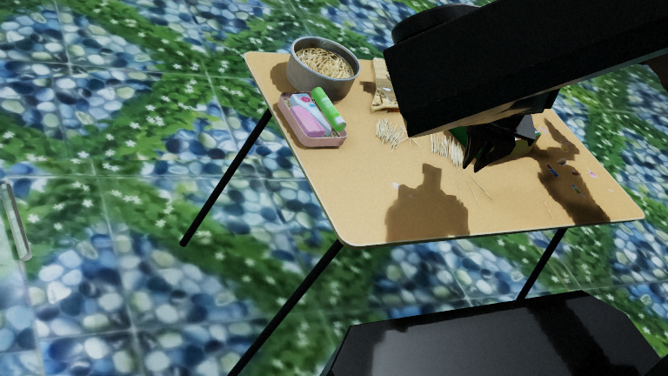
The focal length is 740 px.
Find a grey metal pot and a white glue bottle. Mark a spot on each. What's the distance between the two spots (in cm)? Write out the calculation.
Grey metal pot: at (302, 83), depth ≈ 114.2 cm
White glue bottle: at (304, 98), depth ≈ 110.6 cm
Gap in the image plane ≈ 2.8 cm
Depth gap = 114.2 - 110.6 = 3.6 cm
Straight-line distance = √(gap in the image plane² + depth gap²) = √(2.8² + 3.6²) = 4.6 cm
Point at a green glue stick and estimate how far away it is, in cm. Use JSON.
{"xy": [324, 102], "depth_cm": 110.0}
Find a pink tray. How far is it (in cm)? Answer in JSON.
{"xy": [340, 139], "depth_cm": 107.6}
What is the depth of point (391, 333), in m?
1.05
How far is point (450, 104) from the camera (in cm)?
66.7
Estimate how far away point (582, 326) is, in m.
1.22
